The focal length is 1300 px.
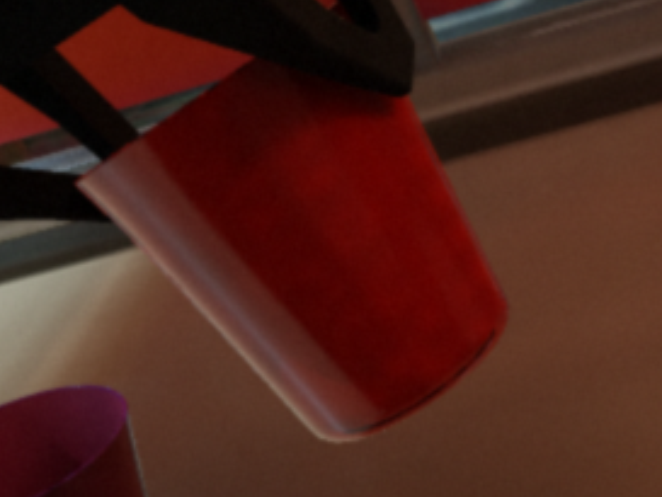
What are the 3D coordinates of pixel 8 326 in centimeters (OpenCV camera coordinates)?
(-18.7, 4.5, 76.1)

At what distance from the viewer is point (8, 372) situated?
692 mm

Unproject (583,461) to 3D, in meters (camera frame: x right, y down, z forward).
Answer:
(0.086, 0.073, 0.441)

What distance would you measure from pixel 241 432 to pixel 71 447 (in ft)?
0.402

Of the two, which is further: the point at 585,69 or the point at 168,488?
the point at 585,69

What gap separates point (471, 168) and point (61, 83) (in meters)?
0.471

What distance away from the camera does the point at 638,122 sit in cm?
74.1

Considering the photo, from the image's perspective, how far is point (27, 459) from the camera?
1.412 feet

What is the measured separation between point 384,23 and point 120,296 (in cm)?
49.9

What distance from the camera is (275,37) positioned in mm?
235

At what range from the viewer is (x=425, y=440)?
48.8 centimetres

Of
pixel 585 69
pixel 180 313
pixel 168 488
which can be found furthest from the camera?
pixel 585 69

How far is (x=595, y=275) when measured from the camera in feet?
1.880

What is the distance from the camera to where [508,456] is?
0.459 m

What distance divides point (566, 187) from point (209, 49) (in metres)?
0.267

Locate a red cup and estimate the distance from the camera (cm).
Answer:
(360, 304), 27.0 cm

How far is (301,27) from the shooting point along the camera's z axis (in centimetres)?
23.6

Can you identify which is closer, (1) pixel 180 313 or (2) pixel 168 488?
(2) pixel 168 488
